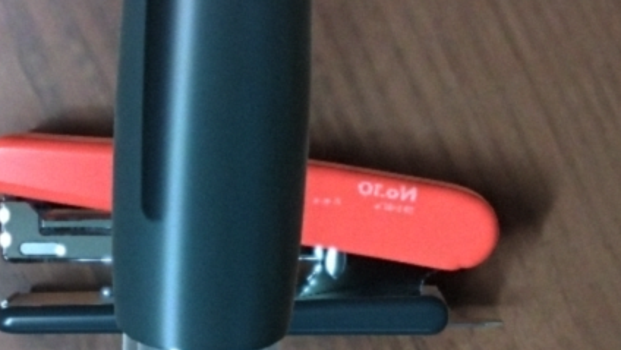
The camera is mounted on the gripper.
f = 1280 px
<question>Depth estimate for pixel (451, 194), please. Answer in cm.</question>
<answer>24.8 cm</answer>
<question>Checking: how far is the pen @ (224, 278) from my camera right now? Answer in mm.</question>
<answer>73 mm</answer>
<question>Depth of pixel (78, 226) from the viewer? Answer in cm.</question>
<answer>25.5 cm</answer>
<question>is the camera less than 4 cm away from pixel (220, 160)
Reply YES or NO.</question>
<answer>NO</answer>
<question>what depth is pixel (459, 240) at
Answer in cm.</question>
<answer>24.8 cm</answer>
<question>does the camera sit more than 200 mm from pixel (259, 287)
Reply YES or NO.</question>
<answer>NO</answer>
